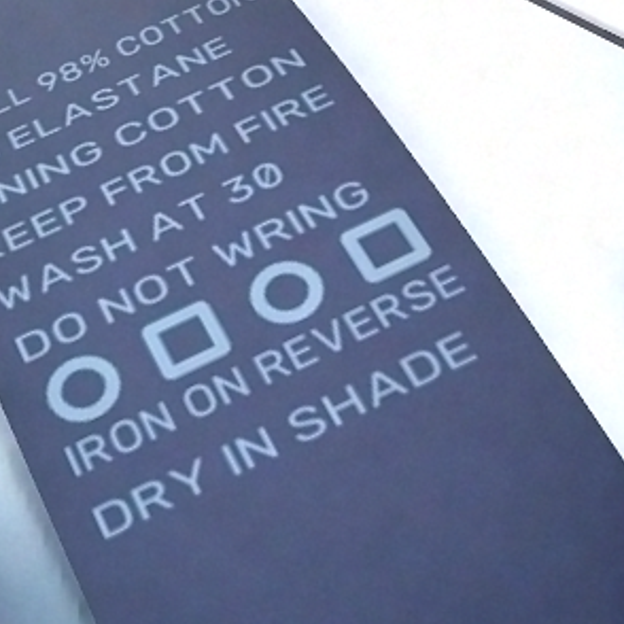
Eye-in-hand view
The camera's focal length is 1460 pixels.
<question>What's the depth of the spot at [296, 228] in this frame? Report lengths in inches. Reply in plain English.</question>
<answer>The camera is separated from the spot at [296, 228] by 4.8 inches.</answer>
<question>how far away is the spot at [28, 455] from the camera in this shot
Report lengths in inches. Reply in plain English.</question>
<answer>The distance between the lens and the spot at [28, 455] is 4.4 inches.</answer>
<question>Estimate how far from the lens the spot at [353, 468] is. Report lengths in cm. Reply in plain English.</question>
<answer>Seen from the camera, the spot at [353, 468] lies at a depth of 11.0 centimetres.</answer>
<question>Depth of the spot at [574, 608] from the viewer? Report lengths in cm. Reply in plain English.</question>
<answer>The distance between the lens and the spot at [574, 608] is 10.4 centimetres.</answer>
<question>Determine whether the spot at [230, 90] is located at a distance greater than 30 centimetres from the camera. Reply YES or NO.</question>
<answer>NO.</answer>
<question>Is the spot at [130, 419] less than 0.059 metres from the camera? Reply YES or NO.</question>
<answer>NO.</answer>
